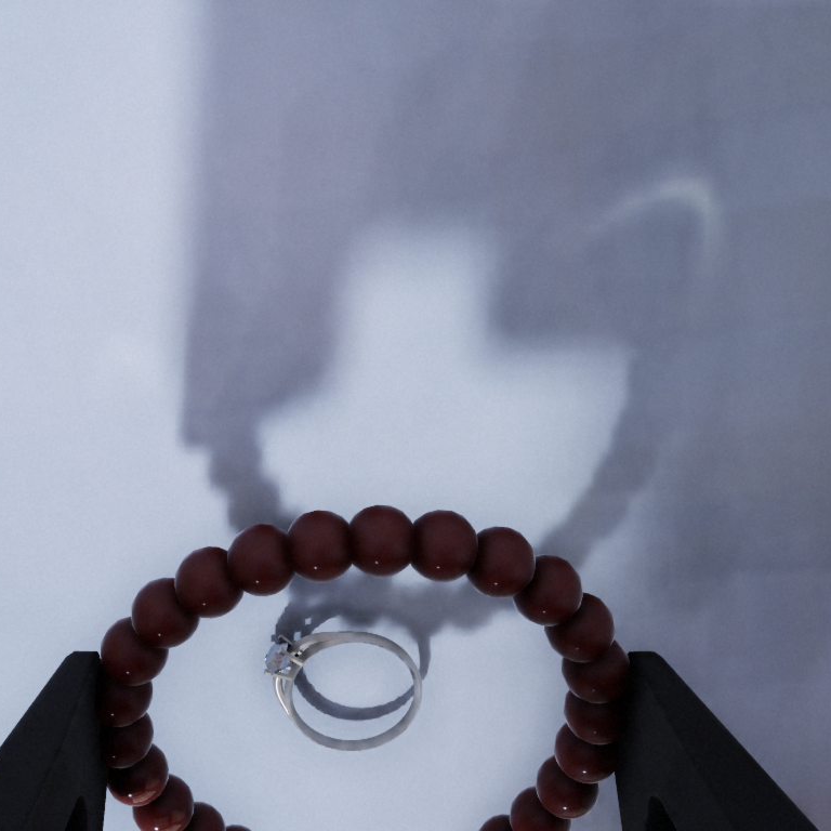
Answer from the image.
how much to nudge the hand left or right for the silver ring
Lining my fingers up with the silver ring takes a sideways move of 4 mm left.
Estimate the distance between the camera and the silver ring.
Judging by eye, the silver ring is 147 mm from the camera.
